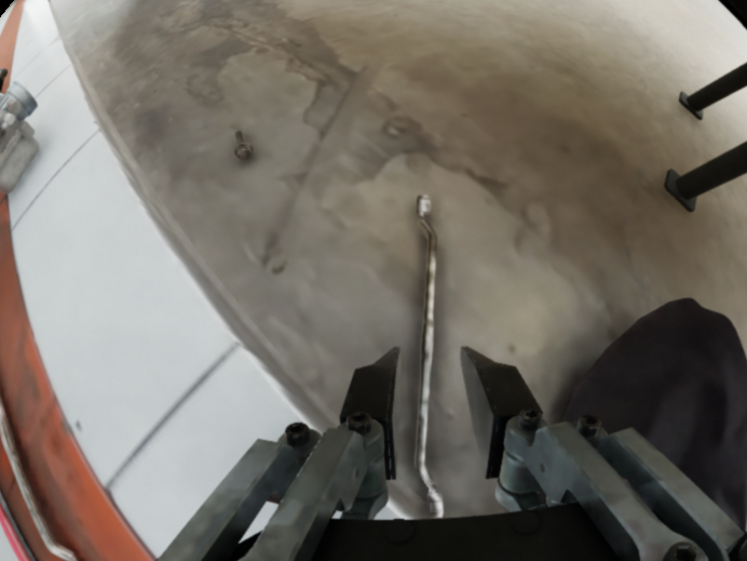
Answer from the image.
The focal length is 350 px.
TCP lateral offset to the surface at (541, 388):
6.1 centimeters right
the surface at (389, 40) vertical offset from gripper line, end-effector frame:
20.8 centimeters up
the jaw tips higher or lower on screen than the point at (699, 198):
lower
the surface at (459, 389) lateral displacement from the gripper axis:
1.6 centimeters right
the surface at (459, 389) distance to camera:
16.8 centimeters
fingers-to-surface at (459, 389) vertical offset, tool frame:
2.9 centimeters down
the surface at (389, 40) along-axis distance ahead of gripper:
16.6 centimeters
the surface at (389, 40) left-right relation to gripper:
left
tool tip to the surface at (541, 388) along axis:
2.5 centimeters
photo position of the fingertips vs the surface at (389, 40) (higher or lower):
lower
